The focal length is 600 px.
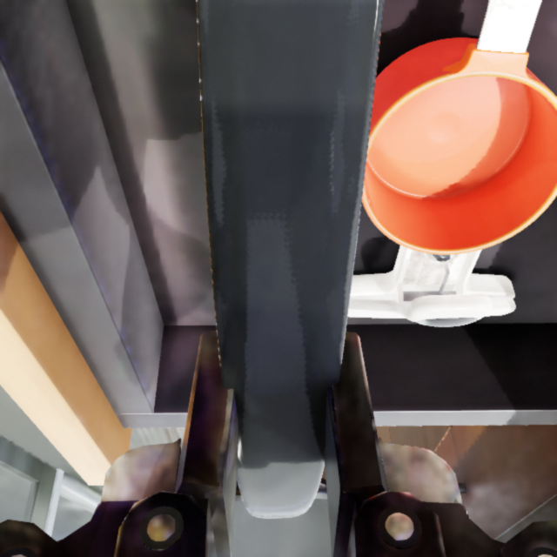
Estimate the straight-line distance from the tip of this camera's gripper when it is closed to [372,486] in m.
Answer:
0.040

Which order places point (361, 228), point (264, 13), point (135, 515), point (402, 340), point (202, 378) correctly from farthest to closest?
point (402, 340)
point (361, 228)
point (202, 378)
point (135, 515)
point (264, 13)

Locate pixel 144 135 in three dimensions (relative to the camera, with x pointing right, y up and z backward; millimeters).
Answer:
(-48, 52, -215)

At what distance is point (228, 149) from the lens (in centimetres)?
7.3

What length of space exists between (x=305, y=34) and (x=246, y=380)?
0.060 meters

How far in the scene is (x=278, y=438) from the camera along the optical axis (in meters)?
0.113

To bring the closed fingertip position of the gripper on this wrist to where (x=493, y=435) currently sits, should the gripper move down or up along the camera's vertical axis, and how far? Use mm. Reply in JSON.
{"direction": "down", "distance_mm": 101}

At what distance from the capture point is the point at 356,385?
0.344ft

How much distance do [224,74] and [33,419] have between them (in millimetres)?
211

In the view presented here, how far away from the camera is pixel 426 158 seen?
0.208 meters

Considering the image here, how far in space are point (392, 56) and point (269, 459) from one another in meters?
0.134

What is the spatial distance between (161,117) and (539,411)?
228 millimetres

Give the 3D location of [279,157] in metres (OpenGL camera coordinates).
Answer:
(0.000, 0.015, -0.074)

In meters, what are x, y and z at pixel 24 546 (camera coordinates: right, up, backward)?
(-0.033, -0.035, -0.078)

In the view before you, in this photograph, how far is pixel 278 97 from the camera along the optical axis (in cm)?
6.8

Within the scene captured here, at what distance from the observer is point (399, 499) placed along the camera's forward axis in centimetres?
8.3

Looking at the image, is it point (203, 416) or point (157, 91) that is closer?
point (203, 416)

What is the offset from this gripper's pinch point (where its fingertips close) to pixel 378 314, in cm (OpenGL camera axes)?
(4.6, 0.1, -15.4)

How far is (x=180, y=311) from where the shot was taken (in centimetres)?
31.3

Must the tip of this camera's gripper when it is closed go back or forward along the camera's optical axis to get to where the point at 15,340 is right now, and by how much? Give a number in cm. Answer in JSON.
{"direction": "forward", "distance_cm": 6.3}

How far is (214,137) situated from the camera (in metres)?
0.072

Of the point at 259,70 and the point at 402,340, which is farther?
the point at 402,340

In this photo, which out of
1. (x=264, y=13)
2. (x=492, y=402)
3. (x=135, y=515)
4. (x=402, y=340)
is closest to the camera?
(x=264, y=13)

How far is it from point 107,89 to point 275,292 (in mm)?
139

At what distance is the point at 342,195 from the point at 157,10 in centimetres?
12.7

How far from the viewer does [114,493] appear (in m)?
0.091

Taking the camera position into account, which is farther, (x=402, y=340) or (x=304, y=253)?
(x=402, y=340)
